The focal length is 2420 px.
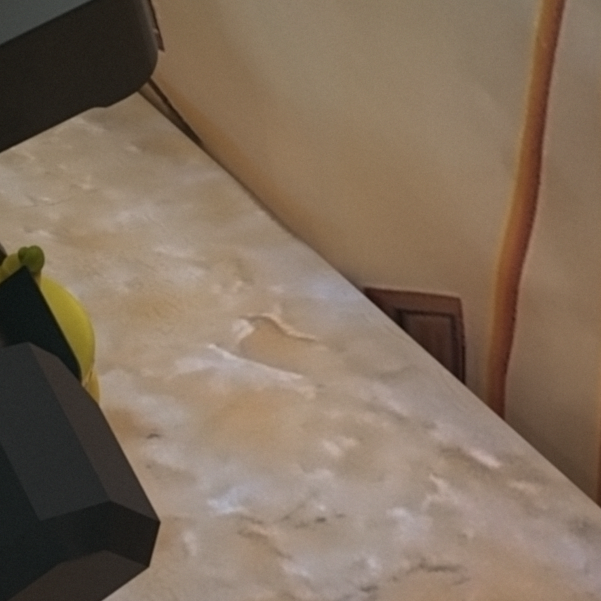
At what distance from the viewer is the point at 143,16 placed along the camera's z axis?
410mm

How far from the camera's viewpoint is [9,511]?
390 mm

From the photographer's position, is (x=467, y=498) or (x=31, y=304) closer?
(x=31, y=304)

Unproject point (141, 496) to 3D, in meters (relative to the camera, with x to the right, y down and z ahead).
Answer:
(-0.027, 0.033, 0.409)

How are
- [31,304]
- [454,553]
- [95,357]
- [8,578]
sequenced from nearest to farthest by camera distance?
[8,578] → [31,304] → [454,553] → [95,357]

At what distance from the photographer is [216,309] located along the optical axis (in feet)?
3.31

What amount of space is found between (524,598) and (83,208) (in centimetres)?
31.1

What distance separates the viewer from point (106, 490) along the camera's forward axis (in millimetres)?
395

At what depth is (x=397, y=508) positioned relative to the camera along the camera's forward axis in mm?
902

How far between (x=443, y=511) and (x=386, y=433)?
0.05 metres

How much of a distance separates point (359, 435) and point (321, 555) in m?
0.07

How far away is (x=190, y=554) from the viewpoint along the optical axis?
87.9 cm

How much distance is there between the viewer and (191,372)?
0.97m

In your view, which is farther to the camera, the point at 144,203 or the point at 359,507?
the point at 144,203

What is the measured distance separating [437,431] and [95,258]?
18.5 cm

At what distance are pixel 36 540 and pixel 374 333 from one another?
0.61 metres

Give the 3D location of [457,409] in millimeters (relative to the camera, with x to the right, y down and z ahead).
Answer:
(62, 43, 953)

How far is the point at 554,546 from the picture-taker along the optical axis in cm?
88.5

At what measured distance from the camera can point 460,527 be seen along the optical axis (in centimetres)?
89.3

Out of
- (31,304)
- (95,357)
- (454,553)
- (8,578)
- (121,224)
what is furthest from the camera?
(121,224)

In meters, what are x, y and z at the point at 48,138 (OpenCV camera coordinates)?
(-0.117, -0.075, 1.121)

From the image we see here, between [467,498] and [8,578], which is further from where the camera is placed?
[467,498]

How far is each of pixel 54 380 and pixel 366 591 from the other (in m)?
0.47
